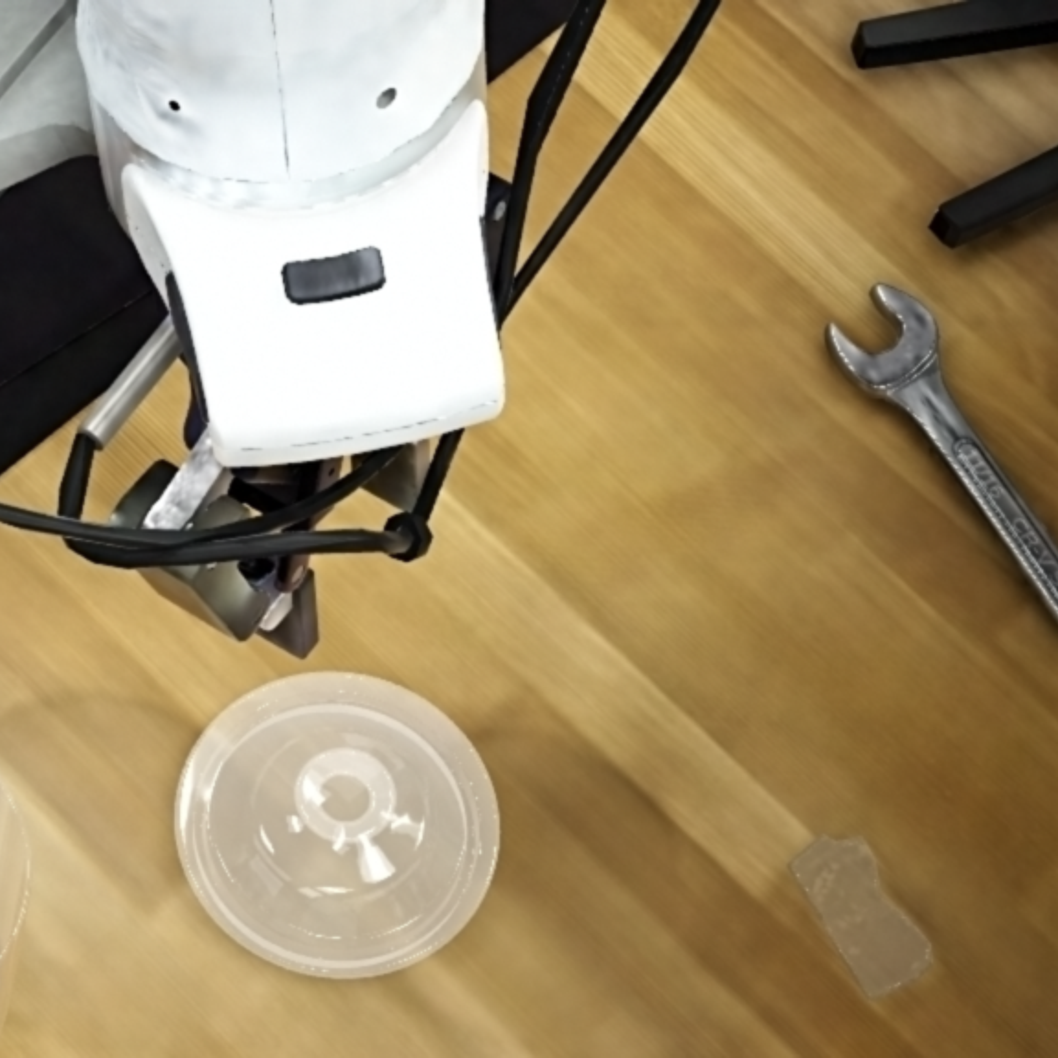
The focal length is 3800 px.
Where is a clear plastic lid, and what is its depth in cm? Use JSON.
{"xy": [399, 860], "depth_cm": 106.7}
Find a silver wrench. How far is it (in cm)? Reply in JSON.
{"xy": [956, 441], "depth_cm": 115.3}
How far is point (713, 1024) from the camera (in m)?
1.075
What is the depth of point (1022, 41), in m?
1.225
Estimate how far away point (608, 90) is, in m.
1.208
